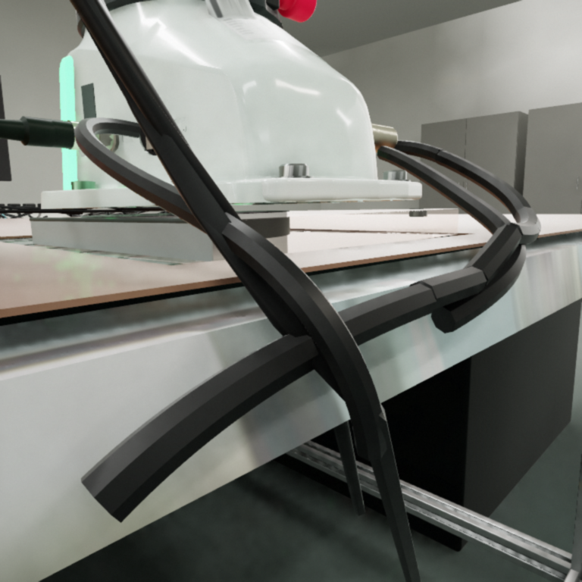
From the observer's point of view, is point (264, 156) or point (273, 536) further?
point (273, 536)

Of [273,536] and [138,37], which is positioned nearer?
[138,37]

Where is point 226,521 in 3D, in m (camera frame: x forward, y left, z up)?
(1.191, 0.160, -0.569)

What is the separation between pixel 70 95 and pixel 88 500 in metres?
0.255

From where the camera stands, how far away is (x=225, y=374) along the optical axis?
0.299 ft

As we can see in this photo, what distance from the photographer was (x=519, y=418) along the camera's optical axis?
4.177 feet

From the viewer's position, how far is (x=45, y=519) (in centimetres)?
8.1

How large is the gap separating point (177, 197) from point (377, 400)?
0.069 metres

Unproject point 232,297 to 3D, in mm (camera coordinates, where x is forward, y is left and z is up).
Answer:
(140, 17, -2)

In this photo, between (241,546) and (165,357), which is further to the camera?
(241,546)

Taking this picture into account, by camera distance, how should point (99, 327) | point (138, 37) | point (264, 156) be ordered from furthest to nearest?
point (138, 37), point (264, 156), point (99, 327)

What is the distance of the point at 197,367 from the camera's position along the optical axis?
10.0cm

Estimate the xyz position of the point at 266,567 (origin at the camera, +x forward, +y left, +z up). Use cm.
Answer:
(103.6, 5.3, -59.5)

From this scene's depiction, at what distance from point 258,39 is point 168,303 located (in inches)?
6.31

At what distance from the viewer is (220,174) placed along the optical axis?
0.222 m

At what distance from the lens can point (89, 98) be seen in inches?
10.49

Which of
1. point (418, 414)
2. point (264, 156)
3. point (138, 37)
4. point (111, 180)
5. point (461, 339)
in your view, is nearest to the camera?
point (461, 339)

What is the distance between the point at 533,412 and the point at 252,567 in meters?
0.870

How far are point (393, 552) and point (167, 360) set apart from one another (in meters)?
1.165

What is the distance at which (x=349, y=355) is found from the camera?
0.304ft

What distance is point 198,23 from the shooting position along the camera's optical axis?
236 millimetres

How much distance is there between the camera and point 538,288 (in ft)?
0.828

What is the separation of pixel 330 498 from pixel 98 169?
1.202m
